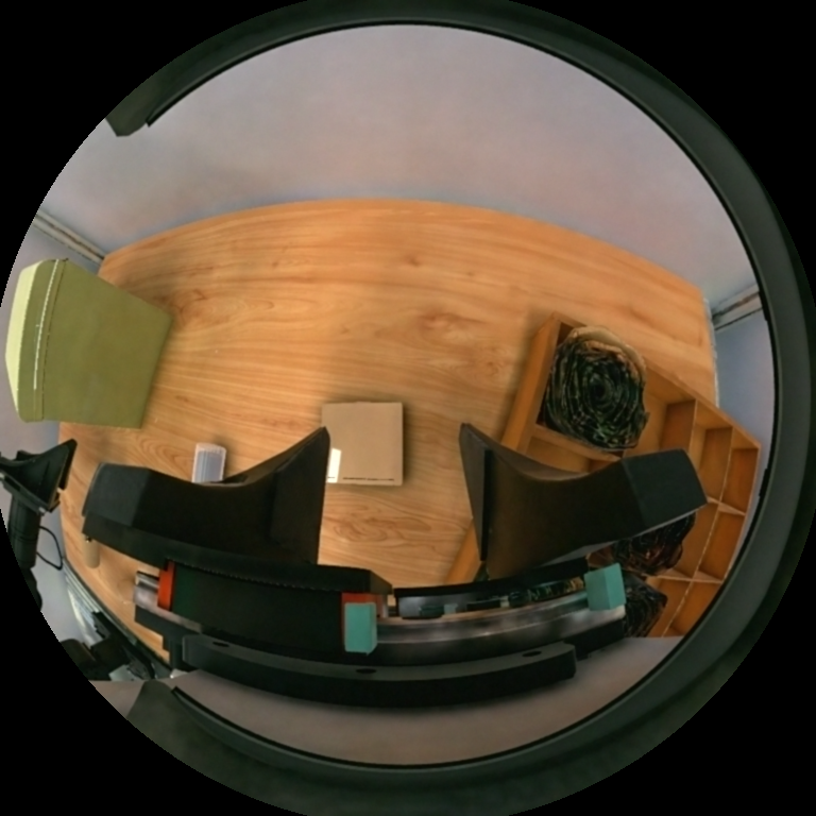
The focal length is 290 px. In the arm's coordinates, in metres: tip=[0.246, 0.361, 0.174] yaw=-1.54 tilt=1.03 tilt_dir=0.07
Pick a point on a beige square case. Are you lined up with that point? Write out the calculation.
Beige square case: pixel (368, 452)
Going straight down, the gripper lands at: (406, 429)
Gap right in the picture ≈ -0.031 m
Gap up in the picture ≈ -0.017 m
Picture right, in the arm's axes = (cos(yaw), sin(yaw)) = (cos(-1.54), sin(-1.54)) = (0.031, -1.000)
Picture up, in the arm's axes = (-sin(yaw), cos(yaw)) = (1.000, 0.031)
Move = gap right × picture right + gap up × picture up = -0.031 × (0.031, -1.000) + (-0.017) × (1.000, 0.031) = (-0.018, 0.030) m
Goal = tip + move = (0.246, 0.361) + (-0.018, 0.030) = (0.228, 0.391) m
Distance to move = √((-0.018)² + 0.030²) = 0.035 m
Lined up (within 0.02 m)? 0.035 ≥ 0.02, so no
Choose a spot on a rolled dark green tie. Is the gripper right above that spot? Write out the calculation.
Rolled dark green tie: pixel (598, 361)
Going straight down, the gripper lands at: (406, 429)
Gap right in the picture ≈ 0.143 m
Gap up in the picture ≈ 0.038 m
Picture right, in the arm's axes = (cos(yaw), sin(yaw)) = (cos(-1.54), sin(-1.54)) = (0.031, -1.000)
Picture up, in the arm's axes = (-sin(yaw), cos(yaw)) = (1.000, 0.031)
Move = gap right × picture right + gap up × picture up = 0.143 × (0.031, -1.000) + 0.038 × (1.000, 0.031) = (0.042, -0.142) m
Goal = tip + move = (0.246, 0.361) + (0.042, -0.142) = (0.288, 0.219) m
Distance to move = √(0.042² + (-0.142)²) = 0.148 m
Lined up (within 0.02 m)? 0.148 ≥ 0.02, so no
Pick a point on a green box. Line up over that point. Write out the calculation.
Green box: pixel (105, 355)
Going straight down, the gripper lands at: (406, 429)
Gap right in the picture ≈ -0.312 m
Gap up in the picture ≈ 0.080 m
Picture right, in the arm's axes = (cos(yaw), sin(yaw)) = (cos(-1.54), sin(-1.54)) = (0.031, -1.000)
Picture up, in the arm's axes = (-sin(yaw), cos(yaw)) = (1.000, 0.031)
Move = gap right × picture right + gap up × picture up = -0.312 × (0.031, -1.000) + 0.080 × (1.000, 0.031) = (0.070, 0.314) m
Goal = tip + move = (0.246, 0.361) + (0.070, 0.314) = (0.316, 0.675) m
Distance to move = √(0.070² + 0.314²) = 0.322 m
Lined up already (within 0.02 m)? 0.322 ≥ 0.02, so no
